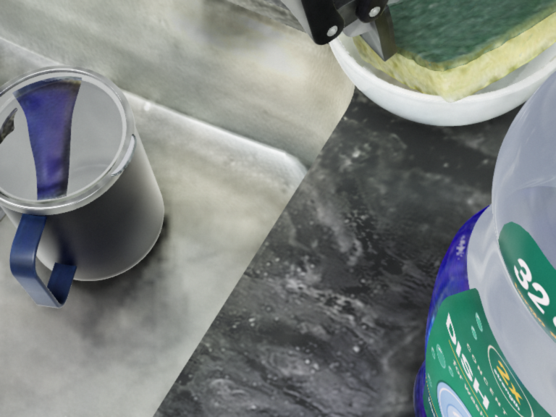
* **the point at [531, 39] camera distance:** 0.411 metres
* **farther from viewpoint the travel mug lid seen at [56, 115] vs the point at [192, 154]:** the point at [192, 154]
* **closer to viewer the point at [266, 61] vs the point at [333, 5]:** the point at [333, 5]
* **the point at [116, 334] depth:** 0.587 metres
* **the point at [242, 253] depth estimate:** 0.604 metres
